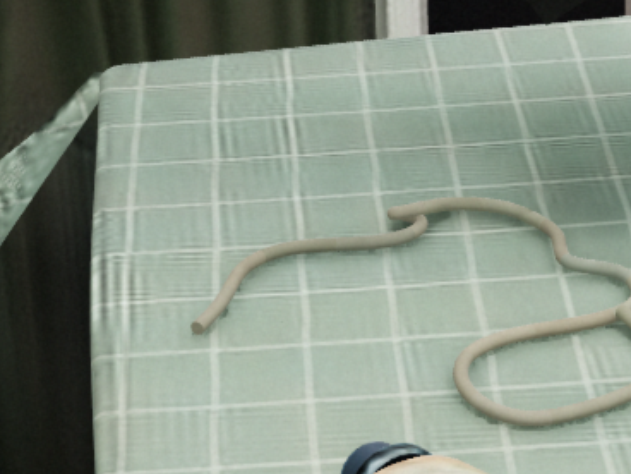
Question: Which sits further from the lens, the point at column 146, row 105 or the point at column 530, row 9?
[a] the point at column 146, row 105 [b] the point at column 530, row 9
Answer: b

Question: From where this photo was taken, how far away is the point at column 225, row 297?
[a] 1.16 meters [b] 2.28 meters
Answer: a

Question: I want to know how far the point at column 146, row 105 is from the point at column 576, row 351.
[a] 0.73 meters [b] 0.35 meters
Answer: b

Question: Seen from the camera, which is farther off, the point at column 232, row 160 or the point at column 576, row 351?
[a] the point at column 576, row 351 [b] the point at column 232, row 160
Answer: b

